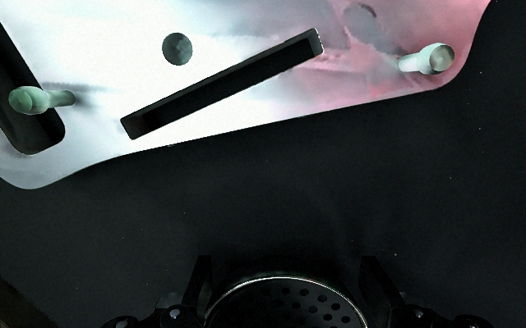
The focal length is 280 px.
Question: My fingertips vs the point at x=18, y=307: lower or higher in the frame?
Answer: In the frame, the fingertips appear higher than the point at x=18, y=307.

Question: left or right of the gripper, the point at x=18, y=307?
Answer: The answer is left.

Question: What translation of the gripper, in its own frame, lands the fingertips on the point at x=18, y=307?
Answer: Move the gripper 0.198 m to the left, 0.058 m down and 0.022 m forward.

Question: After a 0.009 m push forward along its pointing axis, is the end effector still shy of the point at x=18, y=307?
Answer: yes

